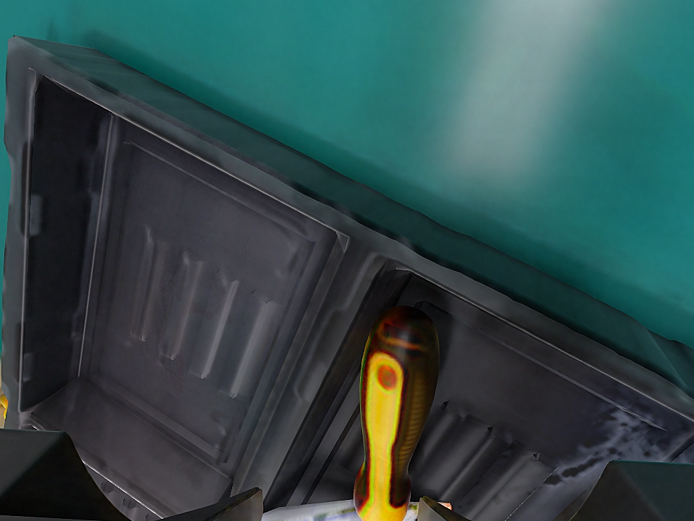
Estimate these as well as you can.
Operator: I want to know how far the yellow handled screwdriver located at (406, 396) is from the camera. Use cm. A rough figure will do. Reply in plain English.
Robot: 16 cm from the camera.
Operator: Which has the larger depth value, the spot at pixel (440, 143) or the spot at pixel (273, 222)? Reply in plain English.
Robot: That would be the spot at pixel (273, 222).
Operator: How far into the scene is the spot at pixel (141, 277), counting from the camera? Use cm. A rough figure will do. Reply in plain English.
Robot: Somewhere near 23 cm.
Operator: How far back from the lens is the spot at pixel (25, 46)? Use cm. A rough figure will do. Reply in plain English.
Robot: Maybe 17 cm.
Operator: If I'm looking through this camera, how far away is the spot at pixel (405, 469)? Use cm. A rough figure will do. Reply in plain English.
Robot: About 19 cm.
Operator: Would the spot at pixel (382, 513) be more than 45 cm from the camera in this shot? Return a boolean.
Robot: false
Operator: Quick one: depth of the spot at pixel (357, 93)? Use cm. A rough figure will do. Reply in plain English.
Robot: Maybe 17 cm.
